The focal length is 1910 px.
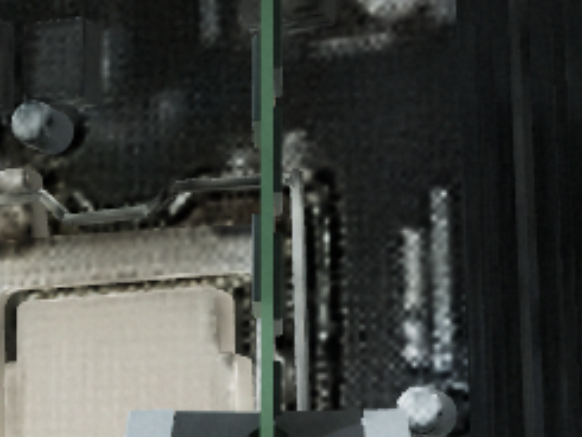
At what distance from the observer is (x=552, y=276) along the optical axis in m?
0.25

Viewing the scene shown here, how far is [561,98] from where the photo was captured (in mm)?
254

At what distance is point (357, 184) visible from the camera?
265mm

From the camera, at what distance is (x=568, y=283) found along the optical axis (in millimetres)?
249

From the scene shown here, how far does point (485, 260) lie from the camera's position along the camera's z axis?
0.25 m

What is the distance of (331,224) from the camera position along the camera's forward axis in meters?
0.27

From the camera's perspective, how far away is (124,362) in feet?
0.86

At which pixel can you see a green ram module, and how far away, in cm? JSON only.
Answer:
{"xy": [271, 181], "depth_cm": 20.0}

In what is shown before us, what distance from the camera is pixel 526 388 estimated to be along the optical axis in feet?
0.81
